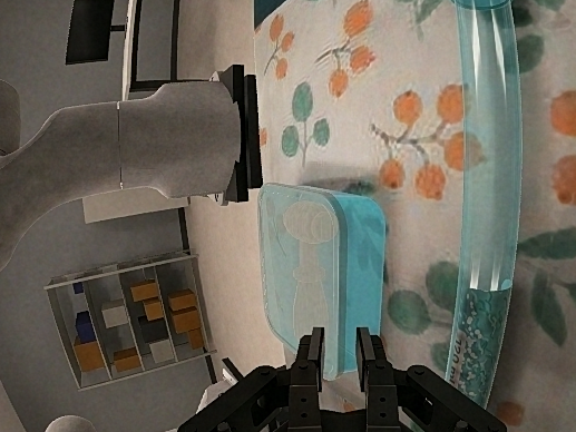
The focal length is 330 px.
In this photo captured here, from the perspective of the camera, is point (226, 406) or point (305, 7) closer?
point (226, 406)

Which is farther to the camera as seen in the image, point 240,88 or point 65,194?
point 240,88

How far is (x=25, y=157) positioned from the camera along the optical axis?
269mm

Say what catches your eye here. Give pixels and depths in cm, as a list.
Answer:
- blue green toy tube [489, 18]: 10.3 cm

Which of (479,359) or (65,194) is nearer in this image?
(479,359)

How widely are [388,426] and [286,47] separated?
12.07 inches

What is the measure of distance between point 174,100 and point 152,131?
51 mm

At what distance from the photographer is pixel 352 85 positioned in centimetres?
22.0

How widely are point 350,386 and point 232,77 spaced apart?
36.3 centimetres

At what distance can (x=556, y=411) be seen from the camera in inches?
4.18

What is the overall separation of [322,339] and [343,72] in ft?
0.599

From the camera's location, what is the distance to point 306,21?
257mm

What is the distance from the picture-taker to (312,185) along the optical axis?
27.8 cm

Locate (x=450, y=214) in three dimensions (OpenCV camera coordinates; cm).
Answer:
(8.7, -0.2, 16.4)

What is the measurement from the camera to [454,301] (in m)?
0.166

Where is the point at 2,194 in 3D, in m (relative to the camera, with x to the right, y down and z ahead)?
(-0.294, -0.032, 0.254)

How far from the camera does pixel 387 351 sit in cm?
21.9

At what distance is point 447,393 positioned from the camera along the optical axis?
11.5 centimetres
